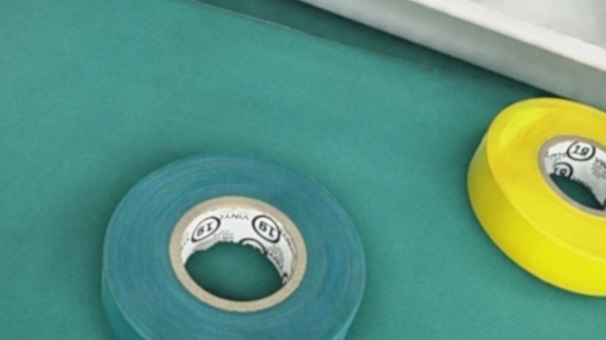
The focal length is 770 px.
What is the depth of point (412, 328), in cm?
23.2
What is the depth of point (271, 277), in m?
0.233
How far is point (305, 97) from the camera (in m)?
0.291
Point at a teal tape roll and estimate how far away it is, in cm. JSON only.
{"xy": [327, 280], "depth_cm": 21.4}
